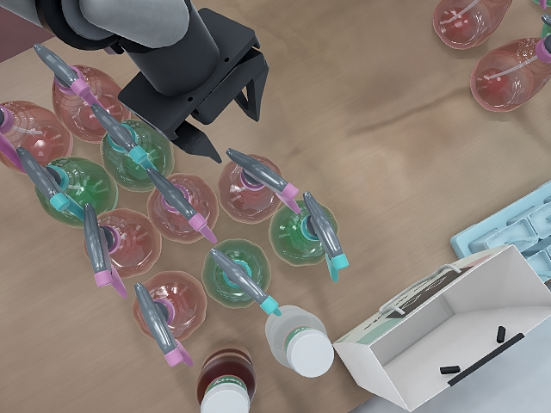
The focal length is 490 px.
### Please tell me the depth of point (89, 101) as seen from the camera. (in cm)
approx. 51.4 centimetres

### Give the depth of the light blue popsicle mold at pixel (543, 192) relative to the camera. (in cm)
approx. 69.2 centimetres

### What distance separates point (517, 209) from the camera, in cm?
approx. 68.5 centimetres

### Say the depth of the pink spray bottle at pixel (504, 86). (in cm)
approx. 64.9 centimetres

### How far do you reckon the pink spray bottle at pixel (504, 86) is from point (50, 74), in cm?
approx. 60.8 centimetres

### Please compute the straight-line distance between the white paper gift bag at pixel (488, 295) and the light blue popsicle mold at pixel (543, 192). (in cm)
approx. 22.5 centimetres

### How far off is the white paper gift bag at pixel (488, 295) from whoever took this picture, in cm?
approx. 55.7 centimetres

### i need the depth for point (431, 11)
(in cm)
approx. 73.3 centimetres

